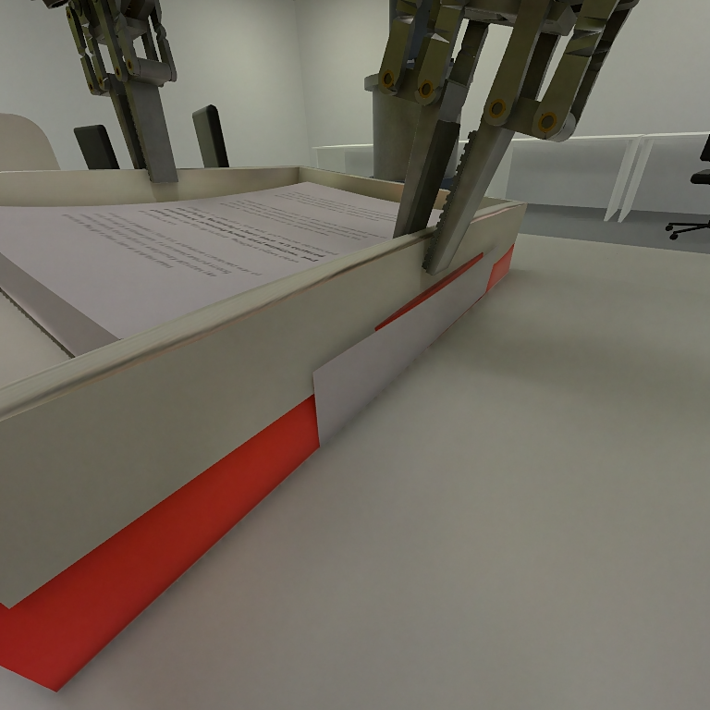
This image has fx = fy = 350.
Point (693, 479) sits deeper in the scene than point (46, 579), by 6 cm.
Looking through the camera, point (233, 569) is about 12 cm away.
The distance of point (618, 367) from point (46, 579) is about 26 cm.
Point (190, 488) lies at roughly 11 cm from the camera.
